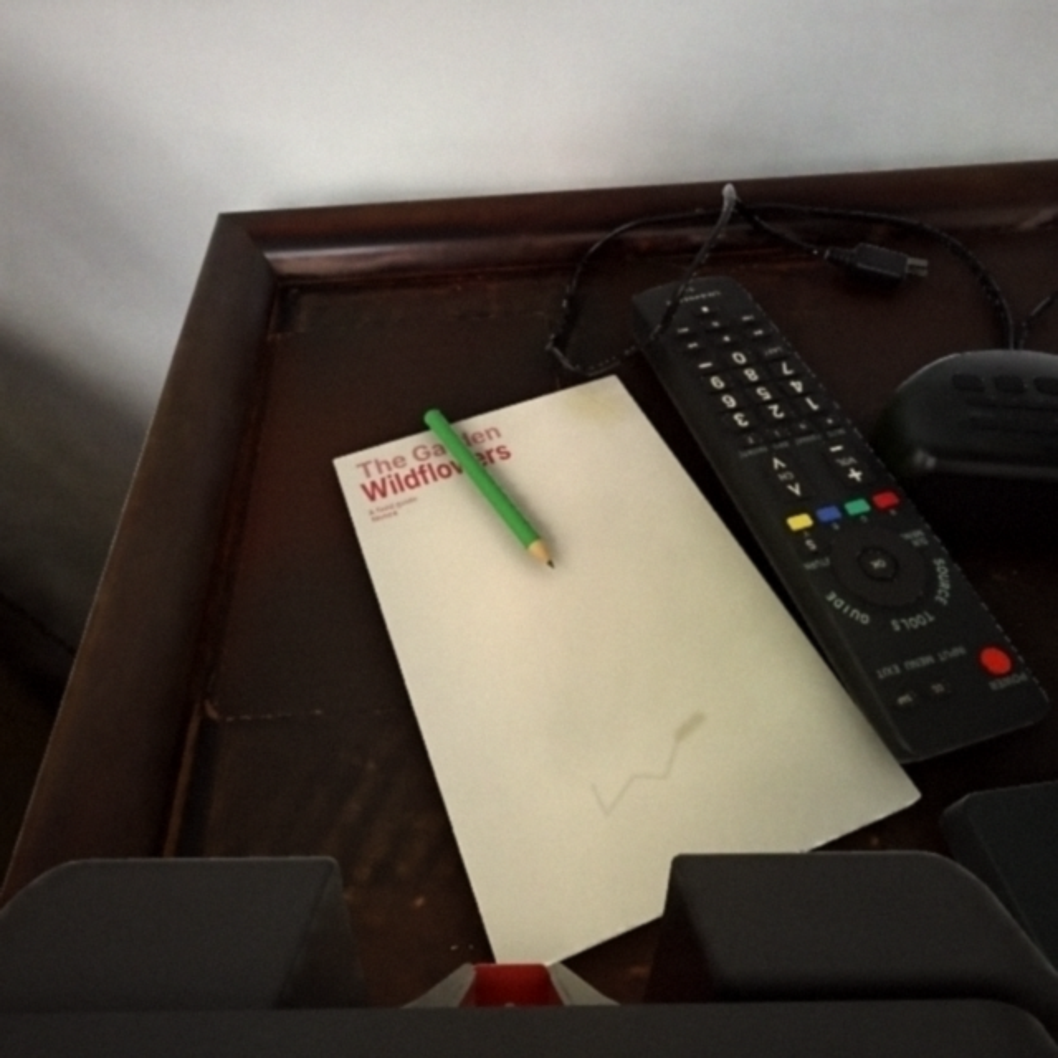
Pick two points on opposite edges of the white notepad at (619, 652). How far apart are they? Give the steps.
Real size ≈ 12.2 cm
Opposite edges: (418, 720), (778, 600)
Size in pixels = √((778 - 418)² + (720 - 600)²) = 379 px
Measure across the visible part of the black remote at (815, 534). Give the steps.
Real size ≈ 5.2 cm
Opposite edges: (772, 564), (894, 480)
Size in pixels = √((894 - 772)² + (564 - 480)²) = 148 px
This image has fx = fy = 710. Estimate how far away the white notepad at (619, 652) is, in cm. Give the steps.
Distance from the camera = focal length × real size / size in pixels = 710 × 12.2 / 379 = 22.9 cm
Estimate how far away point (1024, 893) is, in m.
0.176
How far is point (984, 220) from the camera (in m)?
0.372
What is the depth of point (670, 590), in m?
0.239
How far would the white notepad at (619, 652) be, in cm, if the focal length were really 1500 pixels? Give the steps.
Distance from the camera = focal length × real size / size in pixels = 1500 × 12.2 / 379 = 48.3 cm
